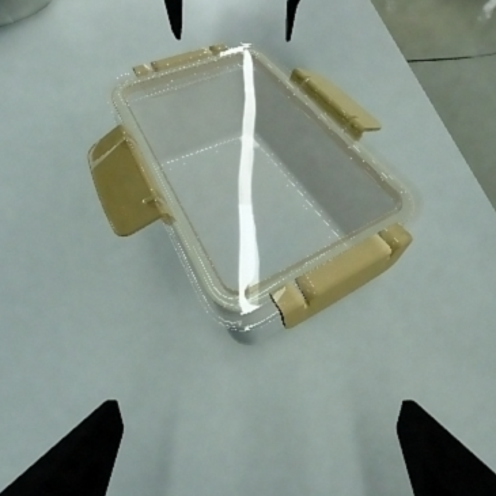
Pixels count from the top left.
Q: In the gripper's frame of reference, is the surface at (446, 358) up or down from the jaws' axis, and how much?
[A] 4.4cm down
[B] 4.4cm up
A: [A]
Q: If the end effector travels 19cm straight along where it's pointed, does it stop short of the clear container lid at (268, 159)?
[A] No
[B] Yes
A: [A]
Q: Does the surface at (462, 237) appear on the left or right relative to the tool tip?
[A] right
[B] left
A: [A]
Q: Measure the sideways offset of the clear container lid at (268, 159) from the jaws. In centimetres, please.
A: 0.4cm right
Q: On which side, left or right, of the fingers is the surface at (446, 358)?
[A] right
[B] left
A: [A]
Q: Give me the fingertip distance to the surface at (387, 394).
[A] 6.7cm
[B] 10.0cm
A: [B]
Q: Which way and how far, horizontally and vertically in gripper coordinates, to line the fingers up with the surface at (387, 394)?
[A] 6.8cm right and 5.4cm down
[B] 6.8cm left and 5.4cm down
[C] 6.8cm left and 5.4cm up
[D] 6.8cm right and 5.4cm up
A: [A]
